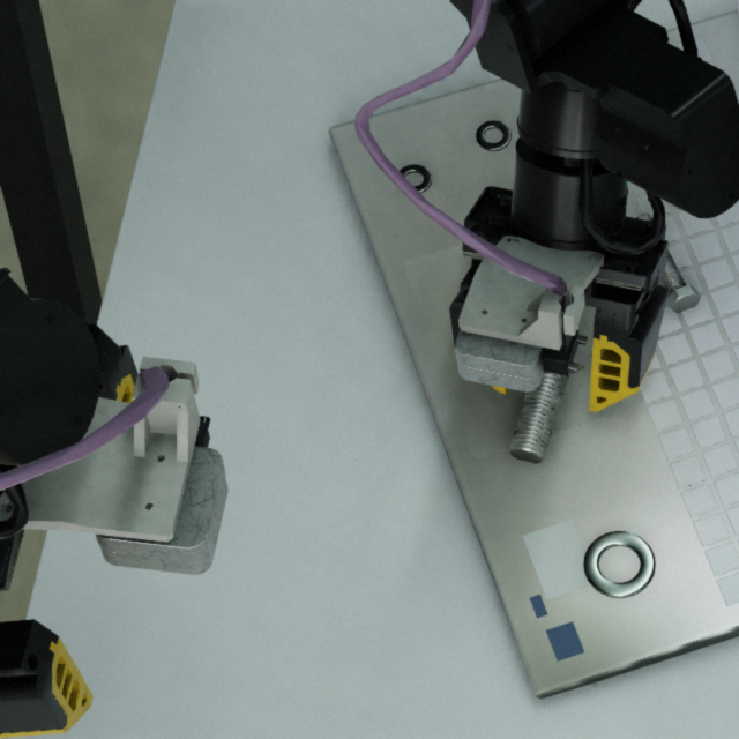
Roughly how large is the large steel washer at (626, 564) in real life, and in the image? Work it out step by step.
True span: about 3.7 cm
Endpoints: (583, 564), (655, 564)
Apparent span = 655 - 583 = 72 px
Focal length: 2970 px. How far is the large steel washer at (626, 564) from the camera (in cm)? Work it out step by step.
Depth = focal length * true span / apparent span = 2970 * 3.7 / 72 = 152.6 cm
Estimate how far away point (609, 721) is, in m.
1.490
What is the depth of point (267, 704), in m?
1.488
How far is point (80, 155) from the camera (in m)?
2.541
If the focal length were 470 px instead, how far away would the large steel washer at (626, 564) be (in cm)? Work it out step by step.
Depth = focal length * true span / apparent span = 470 * 3.7 / 72 = 24.2 cm
